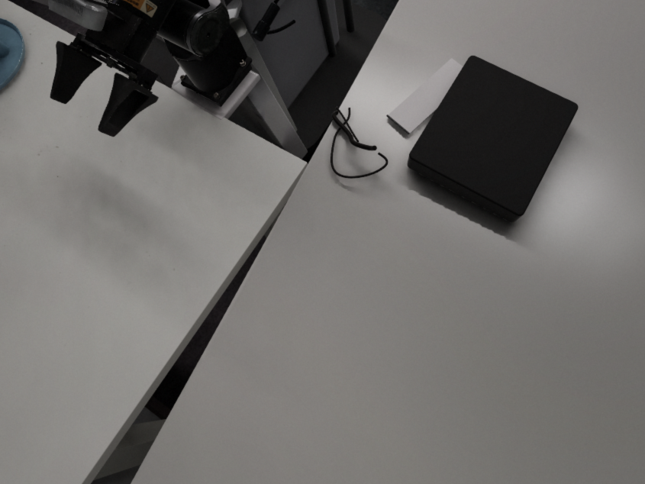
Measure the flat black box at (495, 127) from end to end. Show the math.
Actual size ≈ 20.5 cm
Edge pixels: (460, 195), (521, 77)
Size in pixels = √((521 - 460)² + (195 - 77)²) = 133 px
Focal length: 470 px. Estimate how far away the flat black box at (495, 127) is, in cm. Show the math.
Distance from the camera = focal length · actual size / size in pixels = 470 · 20.5 / 133 = 72.4 cm
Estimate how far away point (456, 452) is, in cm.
56.7
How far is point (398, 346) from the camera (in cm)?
61.4
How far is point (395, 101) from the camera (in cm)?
74.8
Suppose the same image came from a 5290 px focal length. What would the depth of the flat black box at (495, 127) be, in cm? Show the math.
Distance from the camera = focal length · actual size / size in pixels = 5290 · 20.5 / 133 = 815.4 cm
